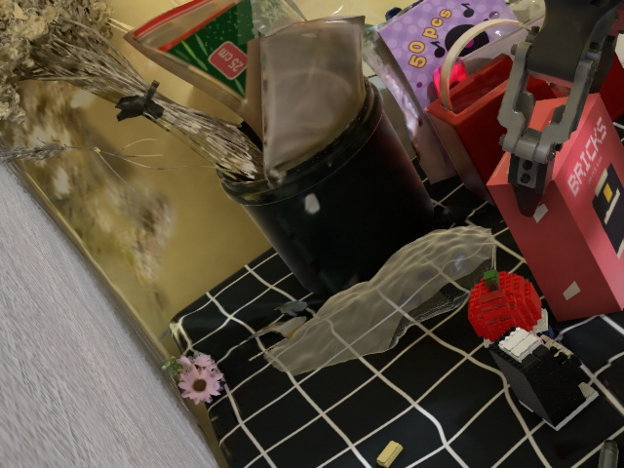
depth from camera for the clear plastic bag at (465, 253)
around 72cm

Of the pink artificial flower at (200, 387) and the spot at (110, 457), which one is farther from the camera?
the pink artificial flower at (200, 387)

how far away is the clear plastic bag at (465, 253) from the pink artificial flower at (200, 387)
around 21cm

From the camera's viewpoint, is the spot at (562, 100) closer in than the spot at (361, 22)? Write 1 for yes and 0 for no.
1

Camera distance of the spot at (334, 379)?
around 74cm

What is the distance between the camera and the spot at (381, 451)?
around 66cm

